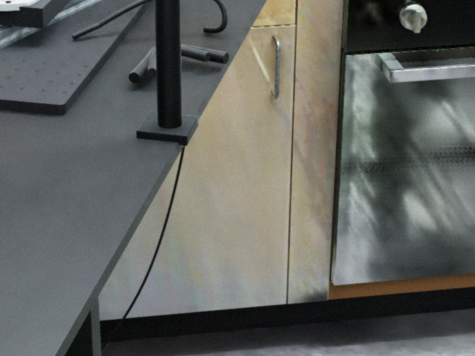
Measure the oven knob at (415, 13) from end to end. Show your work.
True span ≈ 4.6 cm
Endpoints: (406, 28), (421, 5)
Apparent span = √((421 − 406)² + (28 − 5)²) = 27 px
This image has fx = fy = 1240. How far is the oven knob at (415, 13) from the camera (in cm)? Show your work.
Depth = focal length × true span / apparent span = 1240 × 4.6 / 27 = 211.3 cm
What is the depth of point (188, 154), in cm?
218.4
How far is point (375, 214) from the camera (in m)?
2.265
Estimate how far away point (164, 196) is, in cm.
221.4
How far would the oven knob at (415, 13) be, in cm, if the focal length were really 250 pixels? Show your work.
Depth = focal length × true span / apparent span = 250 × 4.6 / 27 = 42.6 cm
